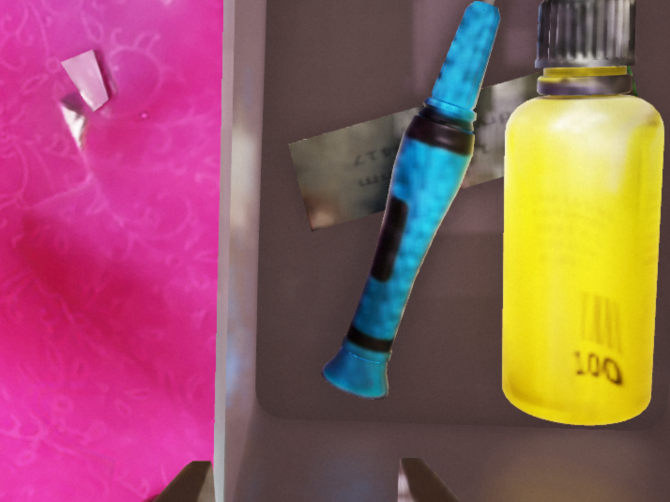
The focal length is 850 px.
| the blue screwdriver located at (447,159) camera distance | 19.4 cm. |
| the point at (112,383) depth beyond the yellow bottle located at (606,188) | 4.9 cm. |
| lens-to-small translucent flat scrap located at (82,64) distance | 21.2 cm. |
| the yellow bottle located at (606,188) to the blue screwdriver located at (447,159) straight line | 3.6 cm. |
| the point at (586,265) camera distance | 18.2 cm. |
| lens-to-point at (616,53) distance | 18.0 cm. |
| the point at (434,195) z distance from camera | 19.6 cm. |
